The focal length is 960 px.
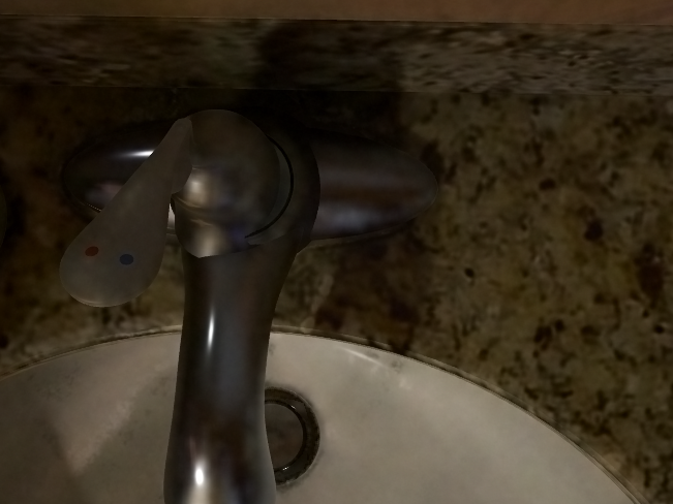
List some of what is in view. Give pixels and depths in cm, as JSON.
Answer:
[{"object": "tap", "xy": [224, 435], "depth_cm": 32.1}]

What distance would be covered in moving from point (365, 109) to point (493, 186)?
0.065 metres

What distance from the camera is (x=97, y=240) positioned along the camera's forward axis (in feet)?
0.857

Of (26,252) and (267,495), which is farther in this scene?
(26,252)

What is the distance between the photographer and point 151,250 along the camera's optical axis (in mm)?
261

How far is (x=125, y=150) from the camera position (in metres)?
0.404

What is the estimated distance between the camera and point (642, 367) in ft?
1.328

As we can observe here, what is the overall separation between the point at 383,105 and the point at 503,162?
58mm

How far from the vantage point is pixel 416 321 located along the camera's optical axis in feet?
1.340

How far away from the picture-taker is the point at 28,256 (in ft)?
1.359

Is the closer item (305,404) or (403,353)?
(403,353)

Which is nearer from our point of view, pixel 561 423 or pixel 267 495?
pixel 267 495

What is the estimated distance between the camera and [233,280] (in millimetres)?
346

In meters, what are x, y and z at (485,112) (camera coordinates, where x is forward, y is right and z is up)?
(0.421, 0.065, 0.061)

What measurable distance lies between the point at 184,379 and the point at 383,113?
0.158 meters

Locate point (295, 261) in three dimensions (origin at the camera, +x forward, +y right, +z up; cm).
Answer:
(41.3, -1.8, -0.4)

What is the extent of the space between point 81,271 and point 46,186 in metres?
0.178

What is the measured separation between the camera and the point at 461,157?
41.9 centimetres
